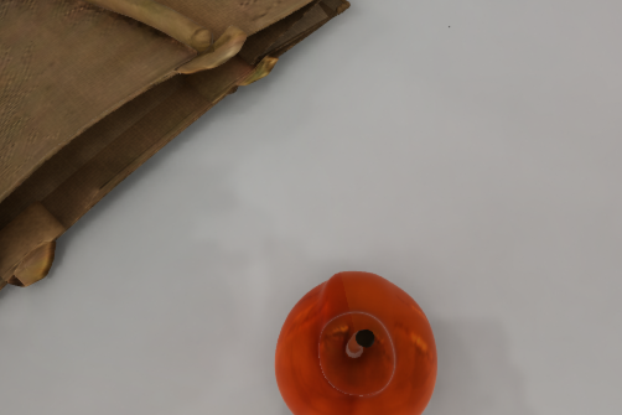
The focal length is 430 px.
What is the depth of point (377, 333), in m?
0.174
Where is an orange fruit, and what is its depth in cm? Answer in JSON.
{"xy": [340, 336], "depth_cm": 17.2}
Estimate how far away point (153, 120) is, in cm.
28.1
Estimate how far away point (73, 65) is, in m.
0.246
